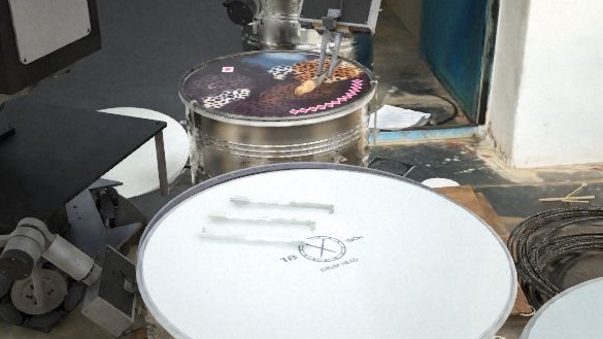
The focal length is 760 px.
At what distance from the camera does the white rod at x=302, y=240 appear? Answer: ~0.98 m.
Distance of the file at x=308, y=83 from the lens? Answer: ~1.50 m.
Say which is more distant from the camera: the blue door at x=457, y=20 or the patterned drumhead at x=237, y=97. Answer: The blue door.
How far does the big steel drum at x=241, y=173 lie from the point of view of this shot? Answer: ~1.17 m.
